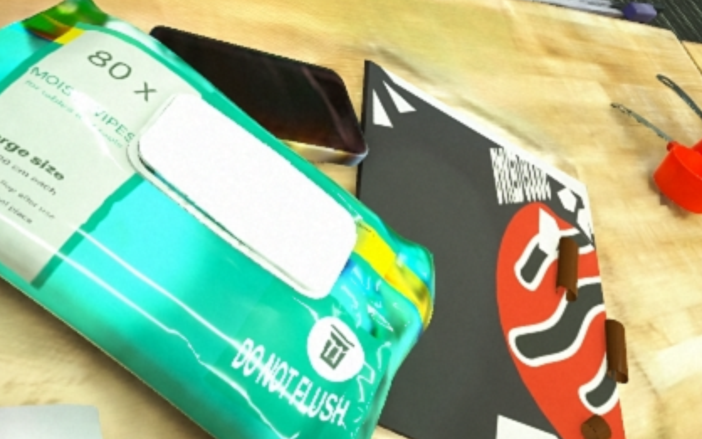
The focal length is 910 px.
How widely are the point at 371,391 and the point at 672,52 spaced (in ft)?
2.614

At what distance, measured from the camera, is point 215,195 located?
406 millimetres

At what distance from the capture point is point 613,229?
0.729 m

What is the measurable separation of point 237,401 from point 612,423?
0.298 metres

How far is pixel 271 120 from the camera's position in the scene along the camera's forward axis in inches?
20.78

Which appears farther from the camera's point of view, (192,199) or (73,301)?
(192,199)

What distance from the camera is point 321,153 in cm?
54.4

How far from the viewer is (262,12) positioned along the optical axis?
60.7cm

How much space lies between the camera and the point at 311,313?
1.317 ft

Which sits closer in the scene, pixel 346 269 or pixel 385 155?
pixel 346 269

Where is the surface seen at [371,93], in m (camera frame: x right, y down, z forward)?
(0.015, -0.086, 0.621)

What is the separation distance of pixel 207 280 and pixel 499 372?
220 mm

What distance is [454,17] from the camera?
0.768 meters

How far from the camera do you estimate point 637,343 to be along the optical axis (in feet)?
2.146

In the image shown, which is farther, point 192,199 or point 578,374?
point 578,374

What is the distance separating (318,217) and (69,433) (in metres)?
0.145

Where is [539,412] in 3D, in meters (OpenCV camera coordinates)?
(0.114, 0.116, 0.537)
